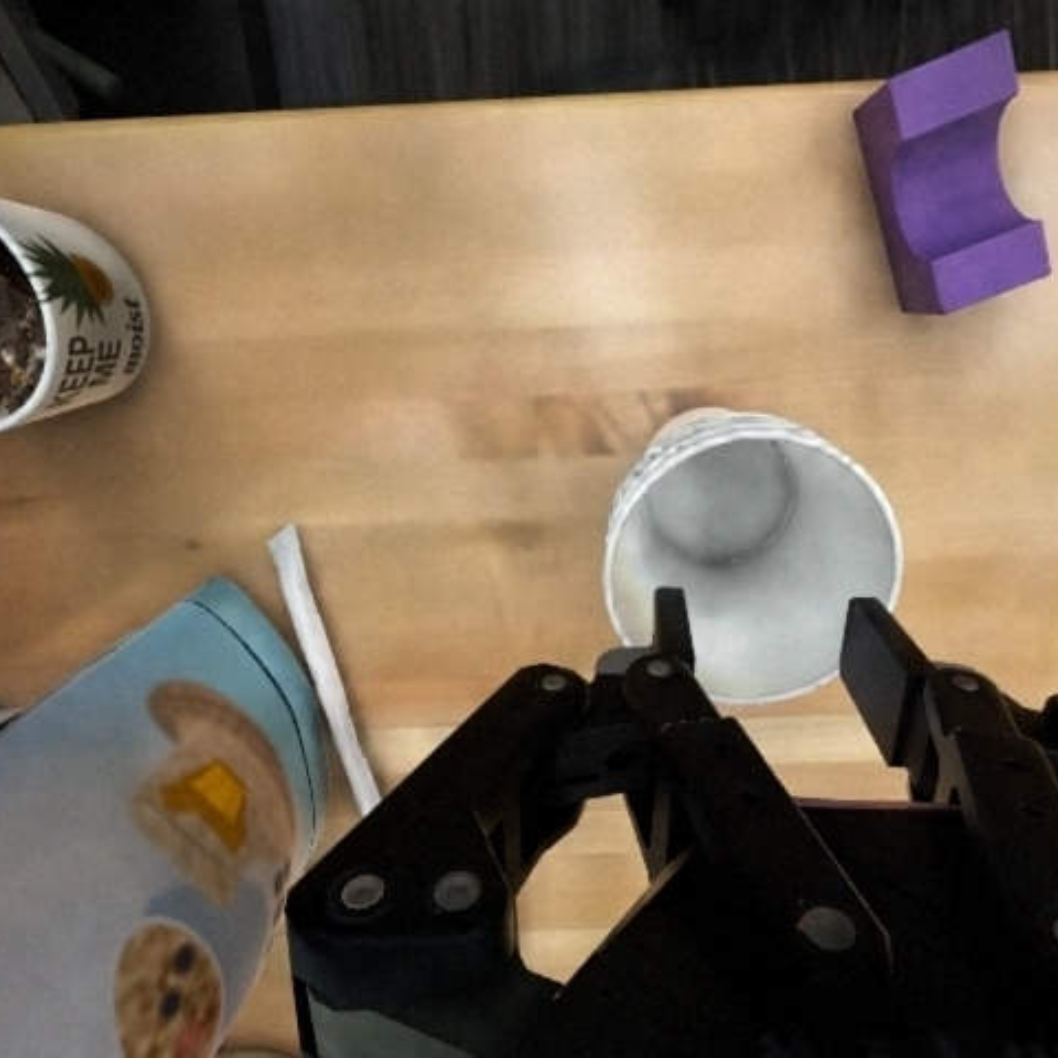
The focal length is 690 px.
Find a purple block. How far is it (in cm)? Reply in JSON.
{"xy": [931, 177], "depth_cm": 23.8}
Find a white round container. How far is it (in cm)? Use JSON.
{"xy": [102, 305], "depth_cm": 24.6}
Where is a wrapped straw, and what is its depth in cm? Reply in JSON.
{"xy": [294, 567], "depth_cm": 30.2}
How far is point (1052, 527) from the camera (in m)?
0.298
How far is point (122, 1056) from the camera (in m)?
0.181
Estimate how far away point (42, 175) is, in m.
0.260
